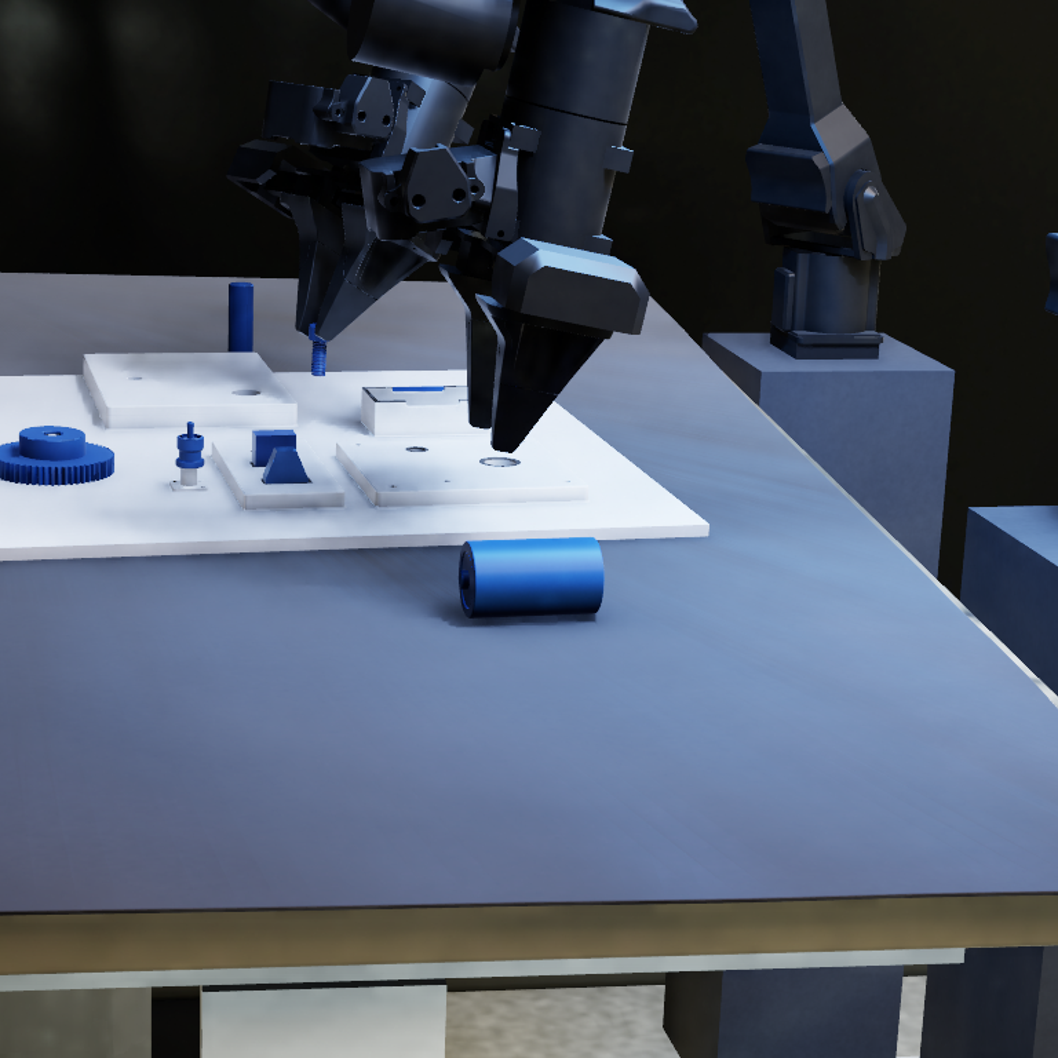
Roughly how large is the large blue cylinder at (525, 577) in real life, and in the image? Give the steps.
Physical span ≈ 6.3 cm
Endpoints: (458, 579), (604, 575)
Apparent span = √((604 - 458)² + (579 - 575)²) = 146 px
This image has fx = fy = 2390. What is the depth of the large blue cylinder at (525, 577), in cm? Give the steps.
Depth = focal length × physical span / apparent span = 2390 × 6.3 / 146 = 103.1 cm
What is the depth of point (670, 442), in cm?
138.4
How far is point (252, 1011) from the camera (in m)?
0.785
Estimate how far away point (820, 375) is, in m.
1.625
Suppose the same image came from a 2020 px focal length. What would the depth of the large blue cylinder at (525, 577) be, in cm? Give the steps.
Depth = focal length × physical span / apparent span = 2020 × 6.3 / 146 = 87.2 cm
